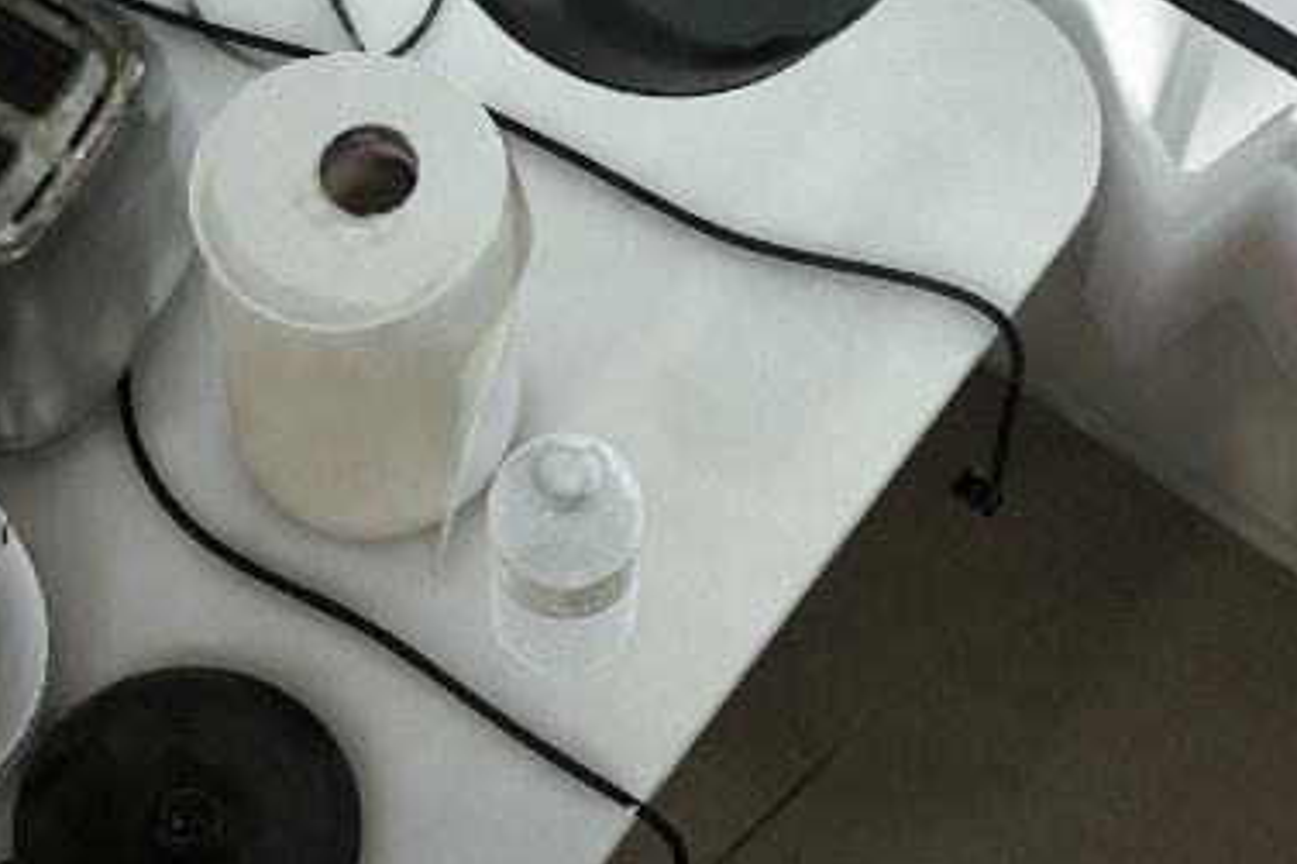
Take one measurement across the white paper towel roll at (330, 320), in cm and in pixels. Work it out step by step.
True span ≈ 12.5 cm
Edges: (217, 343), (519, 282)
Span in the image = √((519 - 217)² + (343 - 282)²) = 308 px
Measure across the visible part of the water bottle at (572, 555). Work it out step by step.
True span ≈ 6.3 cm
Edges: (488, 555), (639, 555)
Span in the image = 639 - 488 = 151 px
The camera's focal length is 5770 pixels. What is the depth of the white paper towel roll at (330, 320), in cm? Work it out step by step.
Distance from the camera = focal length × true span / span in the image = 5770 × 12.5 / 308 = 234.2 cm
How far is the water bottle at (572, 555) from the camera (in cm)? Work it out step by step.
Distance from the camera = focal length × true span / span in the image = 5770 × 6.3 / 151 = 240.7 cm
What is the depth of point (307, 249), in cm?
226.3
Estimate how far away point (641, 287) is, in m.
2.56
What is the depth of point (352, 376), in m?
2.32
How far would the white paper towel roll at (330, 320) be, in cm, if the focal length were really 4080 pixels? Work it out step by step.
Distance from the camera = focal length × true span / span in the image = 4080 × 12.5 / 308 = 165.6 cm
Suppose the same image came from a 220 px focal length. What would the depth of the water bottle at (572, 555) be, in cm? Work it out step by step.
Distance from the camera = focal length × true span / span in the image = 220 × 6.3 / 151 = 9.2 cm
